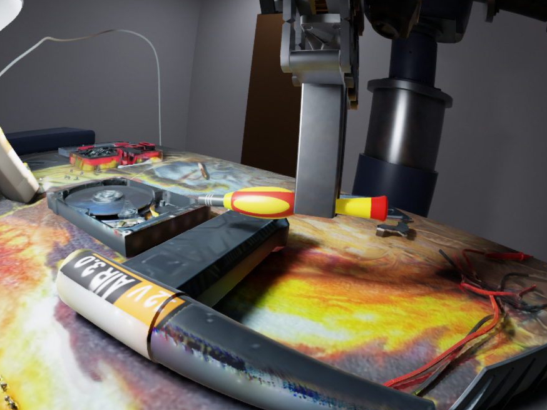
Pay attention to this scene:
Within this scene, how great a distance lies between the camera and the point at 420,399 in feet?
0.25

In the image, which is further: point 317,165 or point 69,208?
point 69,208

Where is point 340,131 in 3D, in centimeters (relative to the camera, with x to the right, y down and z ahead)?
(3.3, -3.6, 13.4)

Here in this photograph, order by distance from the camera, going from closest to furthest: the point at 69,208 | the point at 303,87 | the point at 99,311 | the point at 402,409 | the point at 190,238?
the point at 402,409
the point at 99,311
the point at 303,87
the point at 190,238
the point at 69,208

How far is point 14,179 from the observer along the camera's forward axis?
0.20 metres

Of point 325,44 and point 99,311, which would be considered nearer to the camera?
point 99,311

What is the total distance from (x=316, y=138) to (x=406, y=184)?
1.380ft

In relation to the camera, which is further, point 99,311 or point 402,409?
point 99,311

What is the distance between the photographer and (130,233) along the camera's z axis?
0.583ft

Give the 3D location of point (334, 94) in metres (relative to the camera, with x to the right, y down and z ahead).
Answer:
(0.031, -0.055, 0.133)

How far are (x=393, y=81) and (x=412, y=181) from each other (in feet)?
0.61

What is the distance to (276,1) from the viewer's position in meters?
0.63

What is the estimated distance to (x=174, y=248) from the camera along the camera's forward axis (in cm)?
14.7

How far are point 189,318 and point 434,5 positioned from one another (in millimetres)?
595

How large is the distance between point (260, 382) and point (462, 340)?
117 millimetres

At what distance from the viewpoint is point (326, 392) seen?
0.249 ft

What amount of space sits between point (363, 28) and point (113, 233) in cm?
22.4

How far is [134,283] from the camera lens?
10.4cm

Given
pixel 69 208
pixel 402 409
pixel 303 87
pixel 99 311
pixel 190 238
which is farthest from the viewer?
pixel 69 208

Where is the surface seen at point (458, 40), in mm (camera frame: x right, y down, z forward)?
(415, -363, 466)

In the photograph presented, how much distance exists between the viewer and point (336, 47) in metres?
0.15

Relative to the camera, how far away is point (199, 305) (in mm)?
103

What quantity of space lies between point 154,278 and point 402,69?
56.3 centimetres
